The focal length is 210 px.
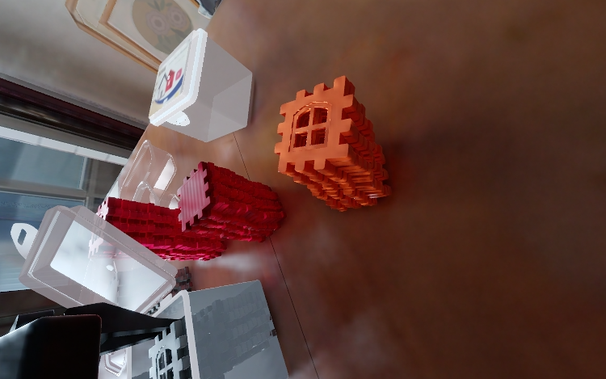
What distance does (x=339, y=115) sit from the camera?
0.12 meters

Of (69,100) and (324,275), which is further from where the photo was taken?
(69,100)

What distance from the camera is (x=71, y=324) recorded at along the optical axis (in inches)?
3.12

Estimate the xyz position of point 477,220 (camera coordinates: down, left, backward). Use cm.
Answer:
(2.0, -11.5, -14.0)

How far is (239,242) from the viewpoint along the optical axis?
0.28 m

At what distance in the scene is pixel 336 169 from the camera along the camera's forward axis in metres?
0.13

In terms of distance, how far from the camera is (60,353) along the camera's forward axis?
0.239 ft

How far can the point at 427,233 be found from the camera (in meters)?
0.16

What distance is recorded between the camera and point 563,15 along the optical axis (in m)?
0.13

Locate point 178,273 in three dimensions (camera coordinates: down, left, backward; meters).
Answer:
(0.129, 0.190, -0.328)

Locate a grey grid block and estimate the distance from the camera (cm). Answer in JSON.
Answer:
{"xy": [180, 364], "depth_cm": 15.5}

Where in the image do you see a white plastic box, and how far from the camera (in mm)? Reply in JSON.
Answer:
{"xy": [203, 69], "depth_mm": 267}

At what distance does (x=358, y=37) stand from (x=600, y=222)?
9.26 inches

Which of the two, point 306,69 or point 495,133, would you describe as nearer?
point 495,133

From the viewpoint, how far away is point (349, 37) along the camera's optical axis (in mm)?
236

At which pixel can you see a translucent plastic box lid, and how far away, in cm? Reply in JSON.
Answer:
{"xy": [71, 242], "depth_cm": 19.0}

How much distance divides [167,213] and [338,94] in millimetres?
243

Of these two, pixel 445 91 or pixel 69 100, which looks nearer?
pixel 445 91

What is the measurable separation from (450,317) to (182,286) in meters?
0.33

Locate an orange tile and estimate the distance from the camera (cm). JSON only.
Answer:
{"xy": [335, 141], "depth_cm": 11.5}

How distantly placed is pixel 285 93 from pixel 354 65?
0.10m

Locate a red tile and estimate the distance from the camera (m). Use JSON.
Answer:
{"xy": [216, 189], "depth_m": 0.189}
